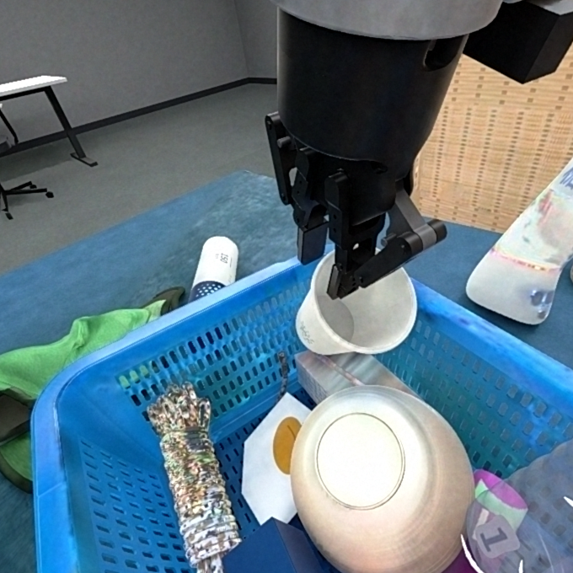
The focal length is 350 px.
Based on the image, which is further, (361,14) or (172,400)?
(172,400)

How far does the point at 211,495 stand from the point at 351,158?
0.21 meters

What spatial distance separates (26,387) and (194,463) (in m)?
0.23

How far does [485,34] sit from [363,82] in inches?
3.09

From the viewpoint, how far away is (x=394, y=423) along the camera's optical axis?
0.651 ft

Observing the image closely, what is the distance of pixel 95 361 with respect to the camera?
0.25 metres

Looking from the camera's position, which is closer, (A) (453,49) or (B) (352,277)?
(A) (453,49)

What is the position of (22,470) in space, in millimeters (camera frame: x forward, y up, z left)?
(304, -156, 222)

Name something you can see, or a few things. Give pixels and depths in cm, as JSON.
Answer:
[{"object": "blue basket", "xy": [63, 411], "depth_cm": 22.5}]

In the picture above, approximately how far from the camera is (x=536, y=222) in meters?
0.28

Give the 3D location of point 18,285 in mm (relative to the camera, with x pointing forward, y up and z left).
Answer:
(562, 1, 412)

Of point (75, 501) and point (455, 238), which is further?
point (455, 238)

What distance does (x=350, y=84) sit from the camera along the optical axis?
0.13 meters

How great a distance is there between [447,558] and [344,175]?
0.704 feet

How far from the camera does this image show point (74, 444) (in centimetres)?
21.2

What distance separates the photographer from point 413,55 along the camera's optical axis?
0.387 ft

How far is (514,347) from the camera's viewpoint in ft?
0.67

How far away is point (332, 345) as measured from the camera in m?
0.25
